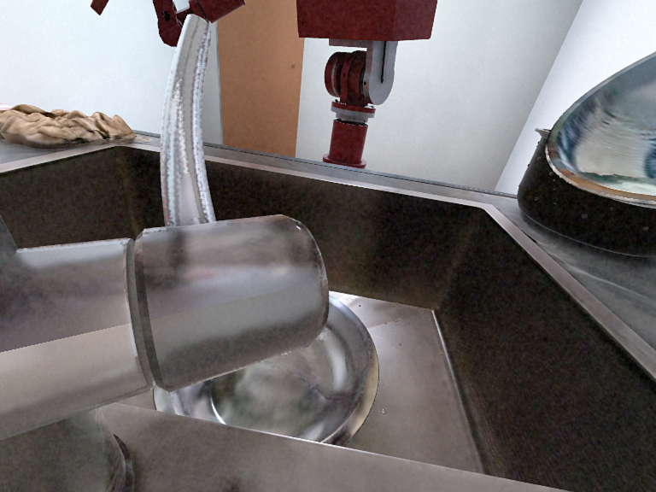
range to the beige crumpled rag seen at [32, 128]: 34 cm
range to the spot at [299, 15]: 67 cm
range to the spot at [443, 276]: 44 cm
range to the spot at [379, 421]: 30 cm
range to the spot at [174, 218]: 6 cm
